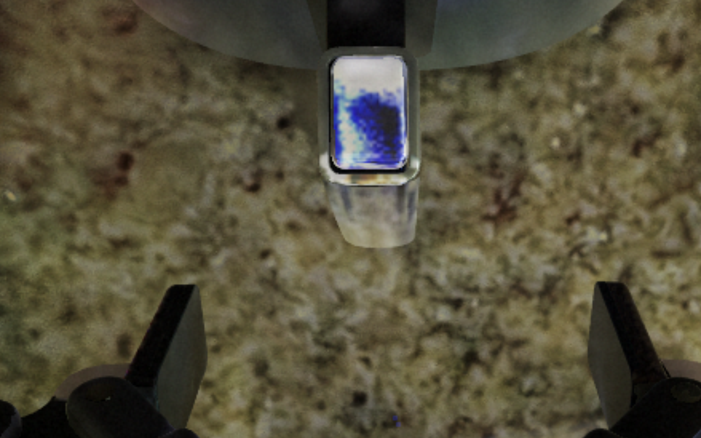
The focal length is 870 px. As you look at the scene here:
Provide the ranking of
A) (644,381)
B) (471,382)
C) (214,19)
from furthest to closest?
(471,382)
(214,19)
(644,381)

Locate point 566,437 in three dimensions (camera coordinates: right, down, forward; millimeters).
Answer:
(102, 103, 402)

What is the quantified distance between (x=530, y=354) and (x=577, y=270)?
1.79 inches

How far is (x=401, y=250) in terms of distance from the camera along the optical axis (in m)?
0.41

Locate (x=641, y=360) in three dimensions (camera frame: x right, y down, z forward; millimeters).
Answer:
(54, 26, 156)

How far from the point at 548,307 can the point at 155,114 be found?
0.687 feet

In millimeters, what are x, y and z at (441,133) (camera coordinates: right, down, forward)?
(44, -41, 416)

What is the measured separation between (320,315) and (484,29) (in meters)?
0.16

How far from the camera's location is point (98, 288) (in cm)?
42.0

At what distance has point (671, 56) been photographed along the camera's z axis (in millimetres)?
413

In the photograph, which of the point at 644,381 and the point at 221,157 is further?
the point at 221,157

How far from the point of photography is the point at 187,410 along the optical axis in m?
0.18

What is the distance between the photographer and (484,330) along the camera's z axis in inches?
16.05

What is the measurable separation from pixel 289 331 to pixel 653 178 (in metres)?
0.19

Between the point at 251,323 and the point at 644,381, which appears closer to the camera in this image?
the point at 644,381

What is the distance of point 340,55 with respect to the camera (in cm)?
26.0

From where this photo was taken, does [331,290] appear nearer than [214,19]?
No

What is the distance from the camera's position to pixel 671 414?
13.8 centimetres

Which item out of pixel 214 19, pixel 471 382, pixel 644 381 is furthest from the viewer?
pixel 471 382

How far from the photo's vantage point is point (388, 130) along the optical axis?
0.827 ft

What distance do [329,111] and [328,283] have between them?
0.536 ft

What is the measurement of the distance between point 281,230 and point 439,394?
0.354ft

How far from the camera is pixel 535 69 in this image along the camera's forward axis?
0.42 m
